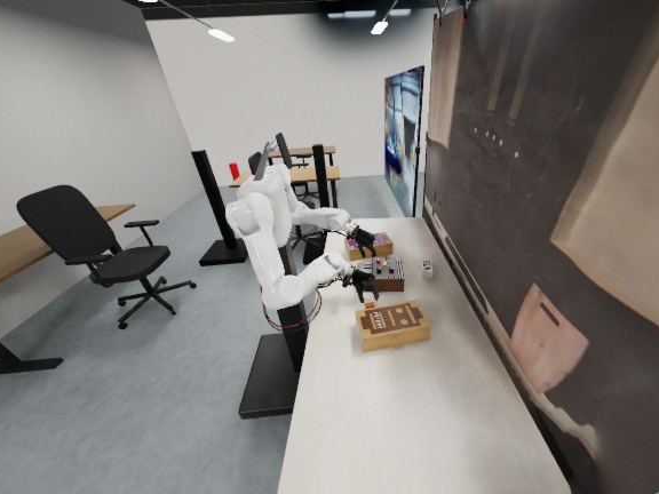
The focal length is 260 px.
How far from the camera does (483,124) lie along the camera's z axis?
974 mm

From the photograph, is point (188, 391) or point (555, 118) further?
point (188, 391)

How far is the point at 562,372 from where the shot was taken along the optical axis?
0.627 meters

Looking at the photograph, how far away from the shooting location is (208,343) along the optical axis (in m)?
2.109

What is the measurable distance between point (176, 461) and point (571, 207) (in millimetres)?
2039

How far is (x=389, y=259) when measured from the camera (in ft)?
4.412

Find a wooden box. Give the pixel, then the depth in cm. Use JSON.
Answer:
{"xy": [409, 336], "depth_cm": 94.9}

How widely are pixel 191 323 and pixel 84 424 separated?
79.6 cm

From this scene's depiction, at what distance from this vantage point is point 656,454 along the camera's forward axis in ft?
1.331

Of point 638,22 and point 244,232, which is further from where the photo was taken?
point 244,232

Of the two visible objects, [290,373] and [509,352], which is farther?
[290,373]

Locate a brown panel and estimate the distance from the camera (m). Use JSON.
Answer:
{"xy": [365, 323], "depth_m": 0.990}

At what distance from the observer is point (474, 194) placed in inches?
42.89

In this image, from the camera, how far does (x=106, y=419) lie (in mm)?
1721

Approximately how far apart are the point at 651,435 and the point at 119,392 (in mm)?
2497

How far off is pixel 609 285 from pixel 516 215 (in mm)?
363

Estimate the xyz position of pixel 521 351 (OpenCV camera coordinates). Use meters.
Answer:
(0.678, 0.364, 0.806)

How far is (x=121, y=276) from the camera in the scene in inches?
86.33

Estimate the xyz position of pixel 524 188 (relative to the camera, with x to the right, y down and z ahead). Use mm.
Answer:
(635, -189, 741)
